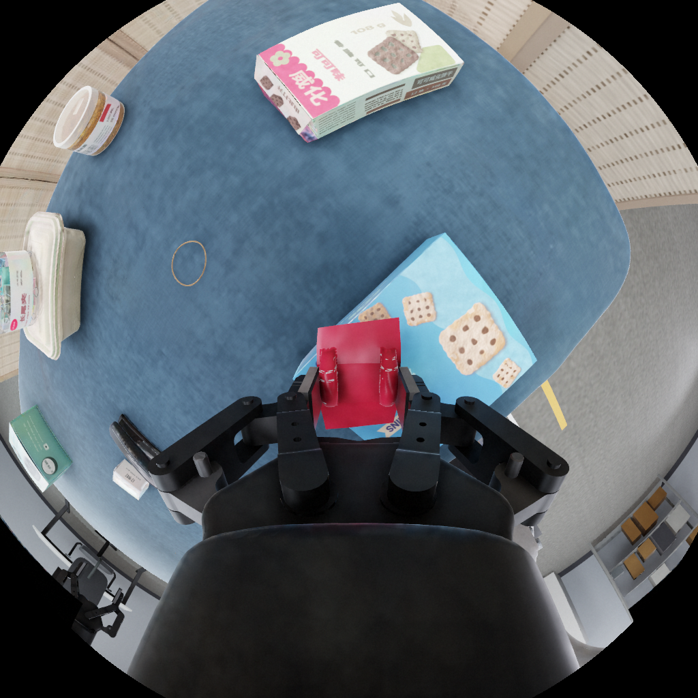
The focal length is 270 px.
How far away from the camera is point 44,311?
0.573 ft

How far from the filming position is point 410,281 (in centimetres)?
18.4

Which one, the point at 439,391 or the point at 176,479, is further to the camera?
the point at 439,391

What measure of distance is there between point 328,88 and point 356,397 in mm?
232

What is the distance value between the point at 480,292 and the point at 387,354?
0.315 feet

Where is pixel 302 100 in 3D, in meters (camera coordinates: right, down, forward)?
(-0.035, -0.191, 0.145)

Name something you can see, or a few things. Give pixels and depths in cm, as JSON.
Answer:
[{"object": "red rectangle", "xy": [360, 399], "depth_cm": 16.1}]

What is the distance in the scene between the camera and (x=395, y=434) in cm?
22.1

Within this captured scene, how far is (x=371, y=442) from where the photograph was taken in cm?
8.7

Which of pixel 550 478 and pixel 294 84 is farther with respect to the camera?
pixel 294 84

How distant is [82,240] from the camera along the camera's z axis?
0.674 feet

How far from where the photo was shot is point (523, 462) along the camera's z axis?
0.226 ft

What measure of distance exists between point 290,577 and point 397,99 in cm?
29.3

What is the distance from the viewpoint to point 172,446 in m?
0.08

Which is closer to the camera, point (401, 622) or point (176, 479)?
point (401, 622)

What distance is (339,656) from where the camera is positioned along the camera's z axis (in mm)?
12

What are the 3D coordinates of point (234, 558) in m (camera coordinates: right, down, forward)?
(-0.014, 0.025, 0.024)

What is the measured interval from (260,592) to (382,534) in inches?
0.60
